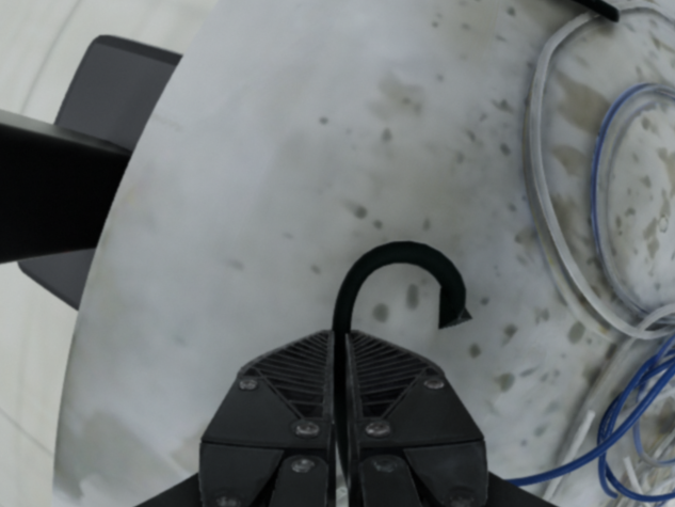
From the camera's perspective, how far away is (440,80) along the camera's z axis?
15.8 centimetres

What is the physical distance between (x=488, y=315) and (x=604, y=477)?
13.6 centimetres

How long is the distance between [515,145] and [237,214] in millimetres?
138

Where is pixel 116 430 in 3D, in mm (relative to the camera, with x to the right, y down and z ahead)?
(-132, 107, 176)

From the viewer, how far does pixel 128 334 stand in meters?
0.170

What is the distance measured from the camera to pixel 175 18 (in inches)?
31.99

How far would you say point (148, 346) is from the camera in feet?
0.559

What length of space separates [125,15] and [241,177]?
1097mm

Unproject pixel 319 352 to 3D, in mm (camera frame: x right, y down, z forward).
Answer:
(-5, 29, 107)

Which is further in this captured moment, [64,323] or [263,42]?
[64,323]

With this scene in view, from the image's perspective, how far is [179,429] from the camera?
0.576 feet

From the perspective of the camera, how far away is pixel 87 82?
57.7cm

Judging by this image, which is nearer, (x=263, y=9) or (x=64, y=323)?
(x=263, y=9)

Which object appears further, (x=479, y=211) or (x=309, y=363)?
(x=479, y=211)

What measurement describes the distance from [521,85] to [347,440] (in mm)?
183

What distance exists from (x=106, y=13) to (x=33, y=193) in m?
0.924

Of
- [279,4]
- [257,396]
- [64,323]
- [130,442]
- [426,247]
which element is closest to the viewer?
[257,396]

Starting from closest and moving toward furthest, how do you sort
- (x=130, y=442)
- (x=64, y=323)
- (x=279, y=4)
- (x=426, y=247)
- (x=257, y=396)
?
(x=257, y=396) → (x=426, y=247) → (x=279, y=4) → (x=130, y=442) → (x=64, y=323)

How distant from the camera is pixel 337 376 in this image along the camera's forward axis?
0.416 feet

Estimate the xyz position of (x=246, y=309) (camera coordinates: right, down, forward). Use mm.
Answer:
(-42, 26, 168)

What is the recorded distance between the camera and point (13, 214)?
0.273 meters

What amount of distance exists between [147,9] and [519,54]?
1098 mm

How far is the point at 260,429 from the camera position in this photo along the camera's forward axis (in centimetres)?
6.5
